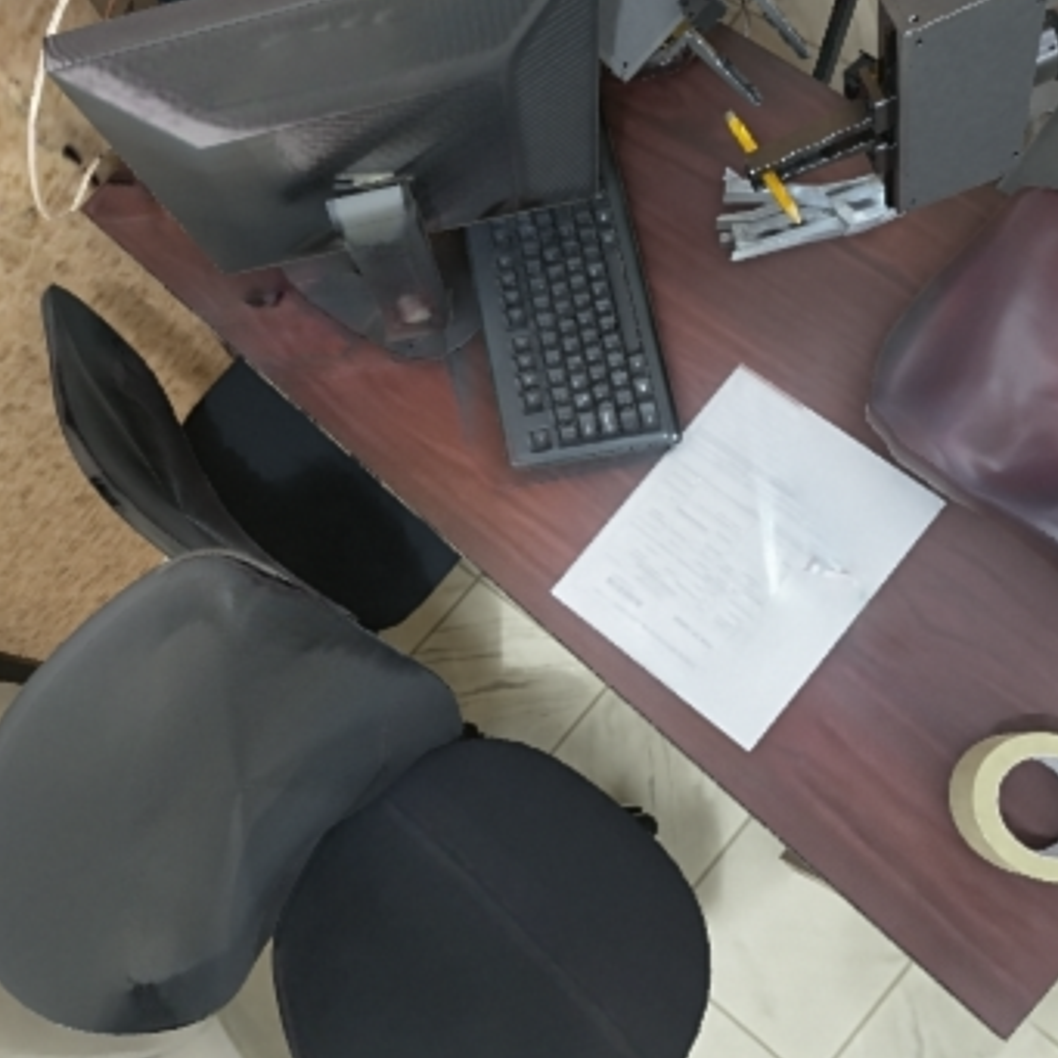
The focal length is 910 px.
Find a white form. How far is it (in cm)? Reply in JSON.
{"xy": [718, 532], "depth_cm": 82.7}
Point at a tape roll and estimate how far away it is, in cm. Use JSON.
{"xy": [972, 777], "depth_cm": 71.4}
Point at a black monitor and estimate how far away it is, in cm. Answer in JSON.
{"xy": [451, 26], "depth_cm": 59.4}
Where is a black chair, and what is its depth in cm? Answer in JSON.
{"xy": [187, 833], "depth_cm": 89.2}
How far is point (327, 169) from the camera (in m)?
0.699
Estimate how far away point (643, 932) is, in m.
1.024
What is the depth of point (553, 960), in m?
1.031
